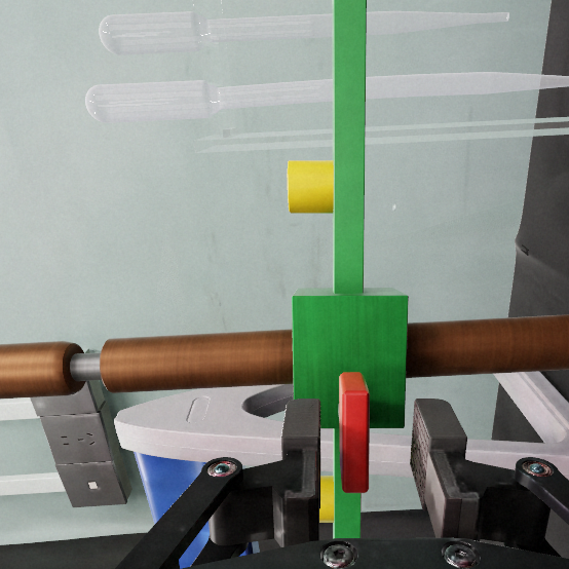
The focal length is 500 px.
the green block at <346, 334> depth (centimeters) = 13
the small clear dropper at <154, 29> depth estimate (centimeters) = 21
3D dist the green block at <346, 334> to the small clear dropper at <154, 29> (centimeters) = 15
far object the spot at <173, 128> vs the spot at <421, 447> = spot at <173, 128>
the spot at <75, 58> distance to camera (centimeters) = 61
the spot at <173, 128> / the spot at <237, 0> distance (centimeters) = 15
